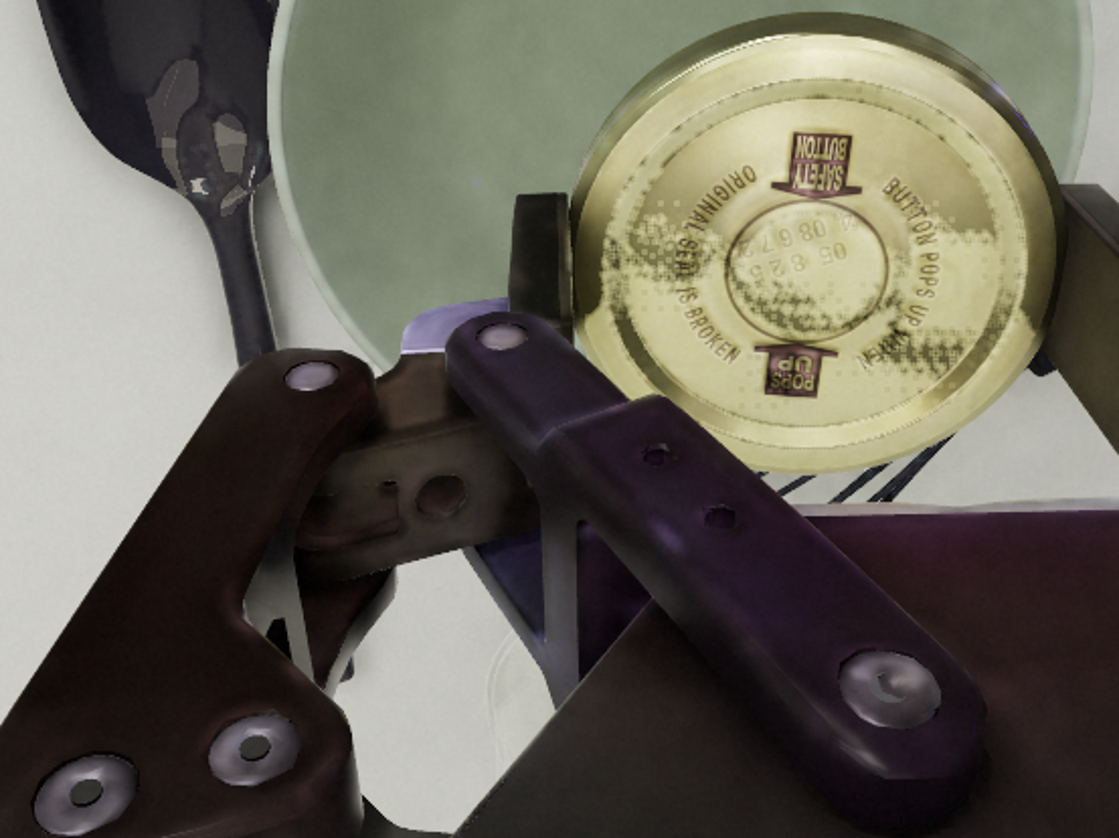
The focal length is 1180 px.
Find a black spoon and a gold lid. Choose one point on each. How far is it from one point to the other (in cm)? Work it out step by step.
Black spoon: pixel (183, 69), depth ≈ 27.6 cm
Gold lid: pixel (897, 213), depth ≈ 15.2 cm
Gap in the image plane ≈ 13.8 cm
Depth gap = 27.6 - 15.2 = 12.4 cm
Total distance = √(gap in the image plane² + depth gap²) = √(13.8² + 12.4²) = 18.6 cm
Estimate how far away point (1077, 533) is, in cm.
9.4
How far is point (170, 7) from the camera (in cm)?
26.8
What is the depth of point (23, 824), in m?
0.069
